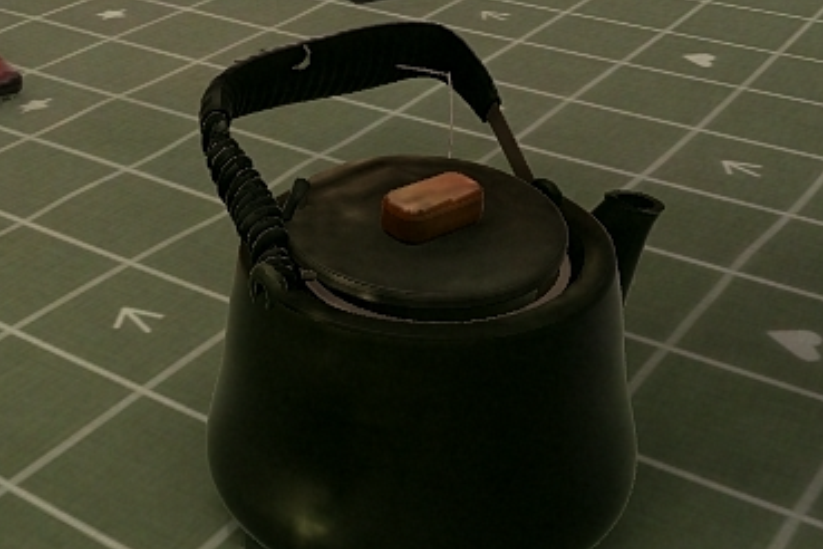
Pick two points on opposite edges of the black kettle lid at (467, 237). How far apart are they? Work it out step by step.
Actual span: about 5.6 cm
Edge pixels: (289, 237), (568, 237)
Span in the image = 568 - 289 = 279 px
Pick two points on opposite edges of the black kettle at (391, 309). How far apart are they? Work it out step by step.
Actual span: about 7.9 cm
Edge pixels: (228, 313), (624, 305)
Span in the image = sqrt((624 - 228)^2 + (313 - 305)^2) = 396 px
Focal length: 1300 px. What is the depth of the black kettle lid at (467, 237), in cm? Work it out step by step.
Distance from the camera = focal length * actual span / span in the image = 1300 * 5.6 / 279 = 26.1 cm
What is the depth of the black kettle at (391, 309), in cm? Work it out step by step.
Distance from the camera = focal length * actual span / span in the image = 1300 * 7.9 / 396 = 25.9 cm
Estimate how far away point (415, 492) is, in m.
0.244
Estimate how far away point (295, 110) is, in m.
0.498
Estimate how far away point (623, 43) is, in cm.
56.1
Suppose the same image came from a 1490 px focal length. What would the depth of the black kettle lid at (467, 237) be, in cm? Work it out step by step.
Distance from the camera = focal length * actual span / span in the image = 1490 * 5.6 / 279 = 29.9 cm
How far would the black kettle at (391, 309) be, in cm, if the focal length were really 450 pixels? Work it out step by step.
Distance from the camera = focal length * actual span / span in the image = 450 * 7.9 / 396 = 9.0 cm
